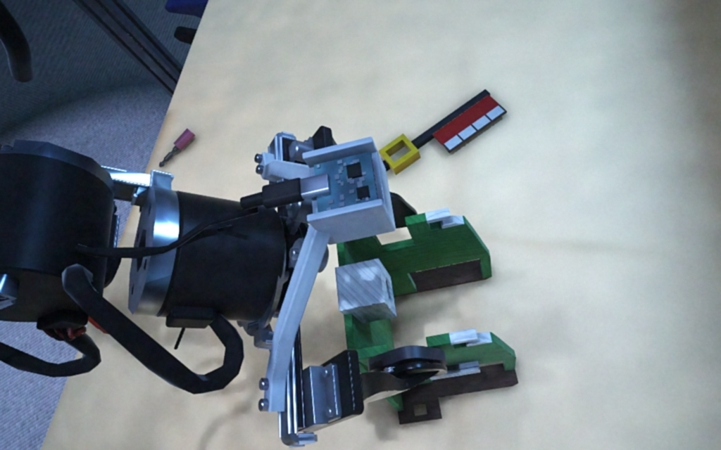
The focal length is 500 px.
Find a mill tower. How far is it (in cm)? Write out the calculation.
Position in the image: (436, 236)
Opposite edges: (343, 314), (466, 219)
Apparent span = sqrt((466 - 343)^2 + (314 - 219)^2) = 155 px
Real span ≈ 10.1 cm
Depth = focal length * real span / apparent span = 500 * 10.1 / 155 = 32.6 cm
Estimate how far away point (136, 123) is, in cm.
167.9
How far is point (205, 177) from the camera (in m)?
0.562
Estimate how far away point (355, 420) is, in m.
0.412
